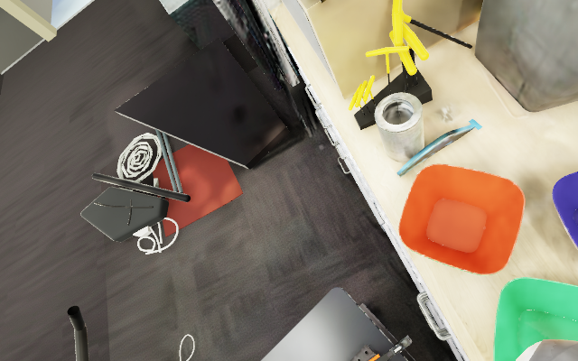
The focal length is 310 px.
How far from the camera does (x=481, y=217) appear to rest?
0.65 meters

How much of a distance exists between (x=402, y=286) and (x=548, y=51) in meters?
1.16

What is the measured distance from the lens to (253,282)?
1776 mm

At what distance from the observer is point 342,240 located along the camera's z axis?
65.36 inches

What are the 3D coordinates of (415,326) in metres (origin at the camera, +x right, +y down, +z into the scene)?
(0.564, 0.649, 1.391)

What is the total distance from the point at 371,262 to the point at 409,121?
1076mm

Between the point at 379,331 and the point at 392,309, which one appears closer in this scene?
the point at 379,331

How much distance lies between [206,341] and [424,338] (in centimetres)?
114.4

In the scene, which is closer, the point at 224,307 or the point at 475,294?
the point at 475,294

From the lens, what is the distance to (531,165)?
0.66m

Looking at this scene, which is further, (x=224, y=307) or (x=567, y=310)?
(x=224, y=307)

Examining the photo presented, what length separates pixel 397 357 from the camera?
727mm

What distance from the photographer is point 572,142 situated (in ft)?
2.13

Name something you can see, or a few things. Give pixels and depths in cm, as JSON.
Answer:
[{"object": "silver metal cylinder", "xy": [398, 111], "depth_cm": 71.1}, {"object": "orange bowl", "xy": [452, 206], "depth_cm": 68.3}, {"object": "yellow rod", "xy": [409, 63], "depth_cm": 65.4}]

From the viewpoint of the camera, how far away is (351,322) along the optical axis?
2.597 feet

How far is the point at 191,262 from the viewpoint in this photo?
6.545ft

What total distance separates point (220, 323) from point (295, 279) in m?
0.51

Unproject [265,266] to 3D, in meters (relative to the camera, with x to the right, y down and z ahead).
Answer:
(-0.131, 0.491, 1.779)
